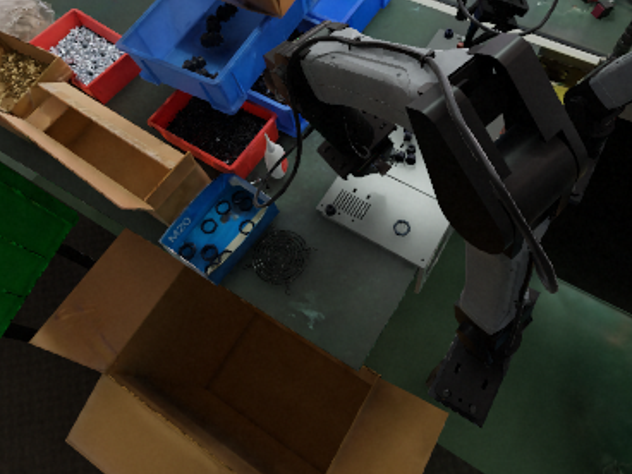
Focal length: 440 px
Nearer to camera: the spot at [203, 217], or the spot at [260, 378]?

spot at [203, 217]

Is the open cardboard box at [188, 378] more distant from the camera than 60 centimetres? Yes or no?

yes

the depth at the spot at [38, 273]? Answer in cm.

115.4

